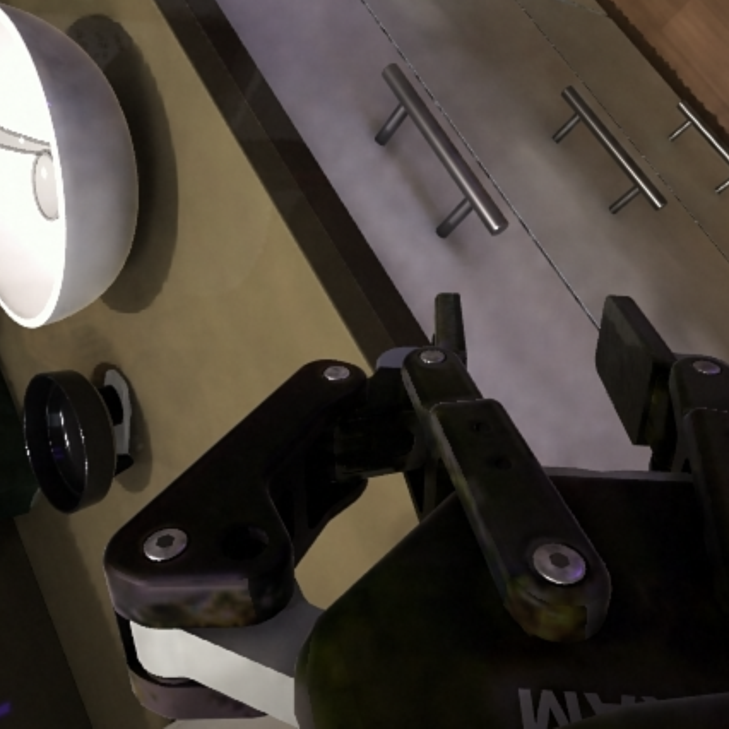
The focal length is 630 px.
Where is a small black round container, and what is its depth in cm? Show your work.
Pixel: (94, 452)
Edges: (75, 371), (80, 509)
Apparent size = sqrt((80 - 75)**2 + (509 - 371)**2) = 138 px
True size ~ 8.7 cm
Distance from the camera = focal length * true size / apparent size = 630 * 8.7 / 138 = 39.7 cm
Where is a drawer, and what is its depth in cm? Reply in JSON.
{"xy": [562, 136], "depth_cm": 54.0}
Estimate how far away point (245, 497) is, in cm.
8.9
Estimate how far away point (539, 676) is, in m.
0.067
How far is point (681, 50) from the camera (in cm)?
98.6
